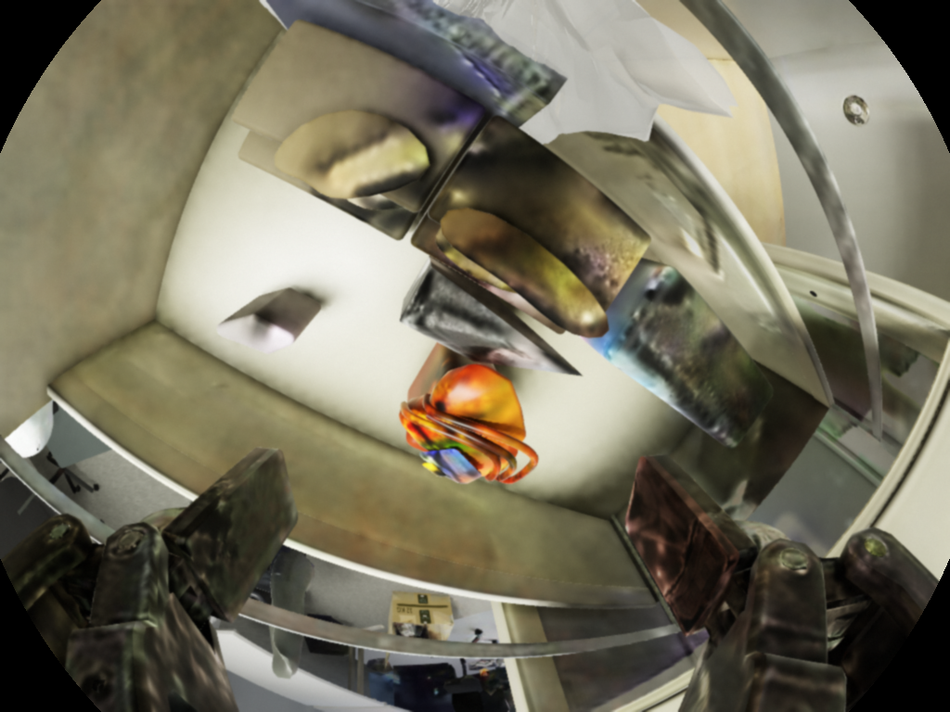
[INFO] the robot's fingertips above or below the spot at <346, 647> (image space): Above
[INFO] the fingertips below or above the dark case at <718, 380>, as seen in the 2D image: Below
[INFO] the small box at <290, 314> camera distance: 24.0 centimeters
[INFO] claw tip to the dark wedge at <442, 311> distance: 14.7 centimeters
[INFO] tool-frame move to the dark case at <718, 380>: Right by 21.4 centimeters, then down by 2.7 centimeters, then forward by 16.5 centimeters
